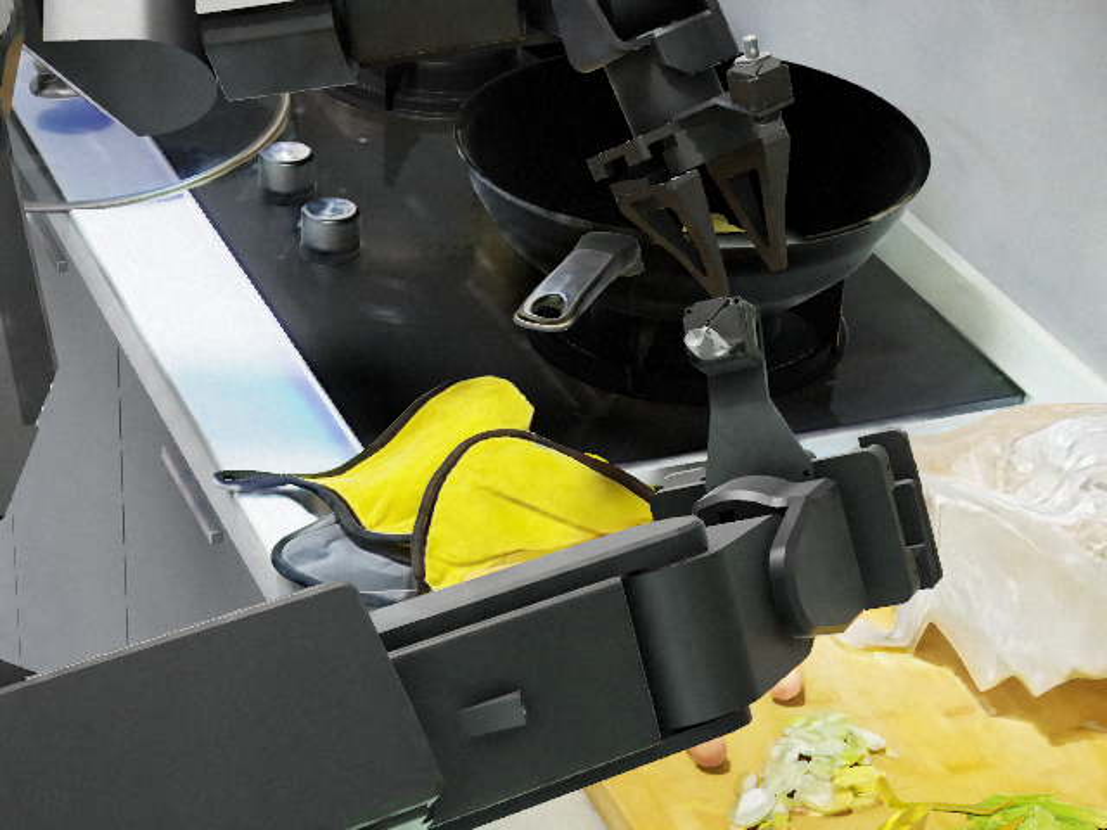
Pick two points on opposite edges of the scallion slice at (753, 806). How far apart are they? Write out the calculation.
True size ~ 2.7 cm
Opposite edges: (726, 816), (776, 799)
Size in pixels = sqrt((776 - 726)**2 + (816 - 799)**2) = 53 px
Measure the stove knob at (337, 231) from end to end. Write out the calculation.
True size ~ 4.1 cm
Opposite edges: (300, 231), (359, 231)
Size in pixels = 359 - 300 = 59 px
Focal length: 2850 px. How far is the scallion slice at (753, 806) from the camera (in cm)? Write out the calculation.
Depth = focal length * true size / size in pixels = 2850 * 2.7 / 53 = 145.2 cm
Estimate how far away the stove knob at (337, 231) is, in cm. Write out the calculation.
Depth = focal length * true size / size in pixels = 2850 * 4.1 / 59 = 198.1 cm
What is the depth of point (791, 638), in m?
1.08
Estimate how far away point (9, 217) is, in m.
1.00
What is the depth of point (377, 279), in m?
2.00
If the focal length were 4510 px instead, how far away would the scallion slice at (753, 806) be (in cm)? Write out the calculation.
Depth = focal length * true size / size in pixels = 4510 * 2.7 / 53 = 229.8 cm
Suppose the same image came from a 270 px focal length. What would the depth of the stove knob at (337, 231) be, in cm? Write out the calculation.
Depth = focal length * true size / size in pixels = 270 * 4.1 / 59 = 18.8 cm
